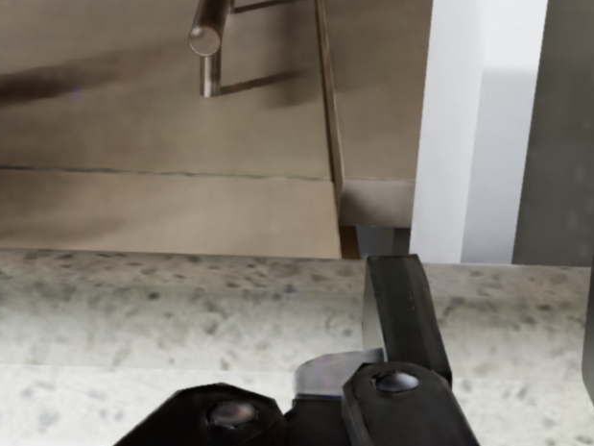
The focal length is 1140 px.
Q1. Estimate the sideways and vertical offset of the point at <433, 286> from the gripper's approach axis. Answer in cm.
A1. 0.3 cm left; 1.8 cm down

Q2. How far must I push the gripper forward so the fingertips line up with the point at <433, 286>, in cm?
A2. 4.9 cm

